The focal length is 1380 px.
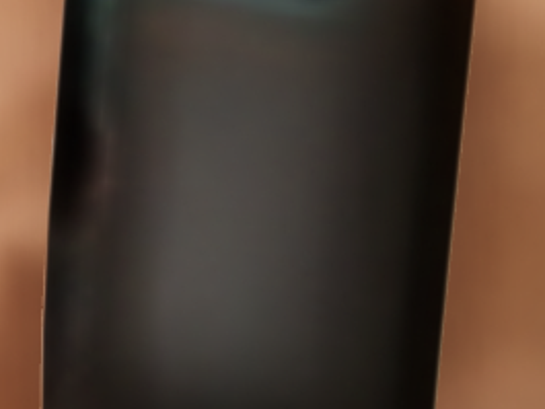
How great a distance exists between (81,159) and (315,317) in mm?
24

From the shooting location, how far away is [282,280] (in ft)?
0.38

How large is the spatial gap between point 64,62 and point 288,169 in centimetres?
2.2

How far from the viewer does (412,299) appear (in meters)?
0.12

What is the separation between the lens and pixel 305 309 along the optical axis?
0.12 m

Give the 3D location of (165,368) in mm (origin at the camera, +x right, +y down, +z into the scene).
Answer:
(-9, 14, 117)

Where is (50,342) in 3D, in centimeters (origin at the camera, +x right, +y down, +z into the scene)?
(-1.9, 1.2, 12.0)

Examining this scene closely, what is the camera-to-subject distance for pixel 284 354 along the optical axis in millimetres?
117

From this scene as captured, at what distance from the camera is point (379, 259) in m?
0.12

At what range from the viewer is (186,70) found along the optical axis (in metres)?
0.12

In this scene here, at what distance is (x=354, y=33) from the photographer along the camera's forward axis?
0.388ft

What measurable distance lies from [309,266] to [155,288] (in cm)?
1.3

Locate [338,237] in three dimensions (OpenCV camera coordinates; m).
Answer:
(0.006, 0.003, 0.117)

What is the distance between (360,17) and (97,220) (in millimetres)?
28

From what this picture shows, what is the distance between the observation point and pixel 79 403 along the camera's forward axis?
0.12 metres

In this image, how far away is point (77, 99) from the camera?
0.12 metres
